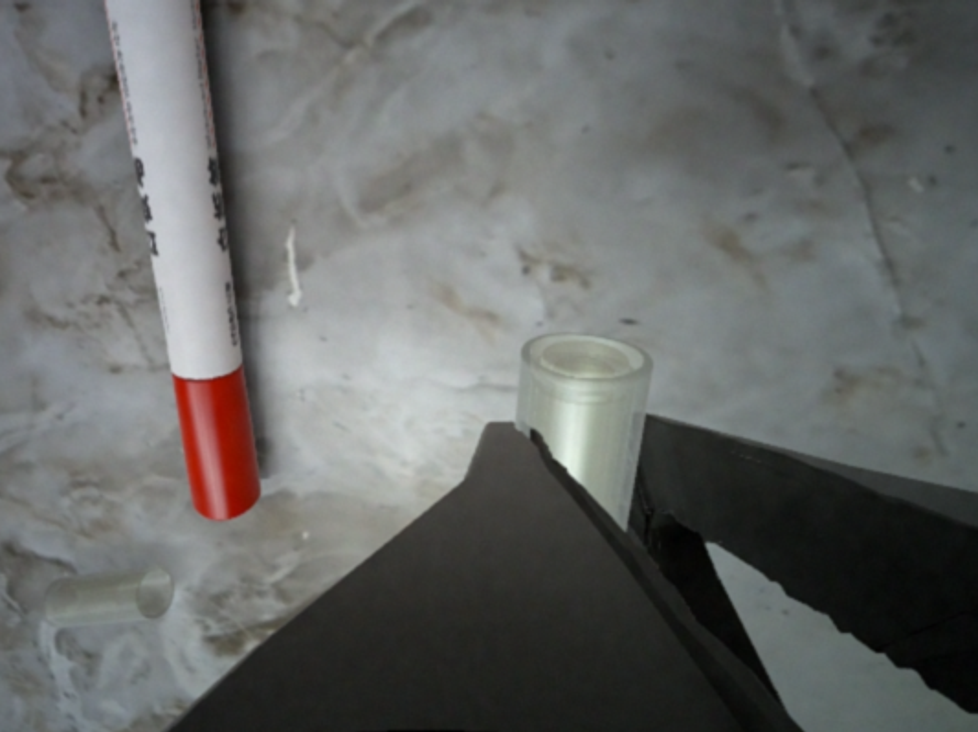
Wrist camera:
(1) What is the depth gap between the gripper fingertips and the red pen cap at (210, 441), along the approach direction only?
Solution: approx. 49 mm
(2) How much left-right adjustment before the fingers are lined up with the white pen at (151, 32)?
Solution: left: 66 mm
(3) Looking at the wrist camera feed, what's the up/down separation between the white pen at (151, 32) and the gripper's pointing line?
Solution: up: 55 mm
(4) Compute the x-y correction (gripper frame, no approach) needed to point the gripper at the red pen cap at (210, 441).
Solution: left: 69 mm, down: 27 mm
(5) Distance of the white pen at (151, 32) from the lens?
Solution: approx. 101 mm
